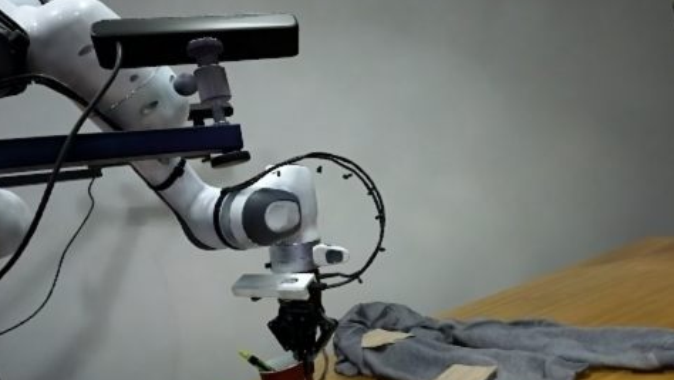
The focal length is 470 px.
**Give me the range from the camera to the grey sweatpants @ [515, 346]. (in m) Just the number.**
0.87

**Guess how far the spot at pixel [430, 147] is from the lens. (in m) Just the number.**
1.51

**Tell me the distance from the viewpoint to the spot at pixel [384, 154]. (in m) Just the number.**
1.46

**Could you estimate how much farther the spot at pixel [421, 50] is from the camera than the spot at pixel [101, 76] in m? Just the number.**
1.03

**From the camera, how far is the spot at pixel [384, 64] in m? Just the number.**
1.50

**Report the point-to-point distance between the grey sweatpants @ [515, 346] and the spot at pixel [569, 172]. (in m) Just the number.**
1.02

**Checking: how far is the spot at pixel [569, 172] from my camera right now in m? Just the number.**
1.67

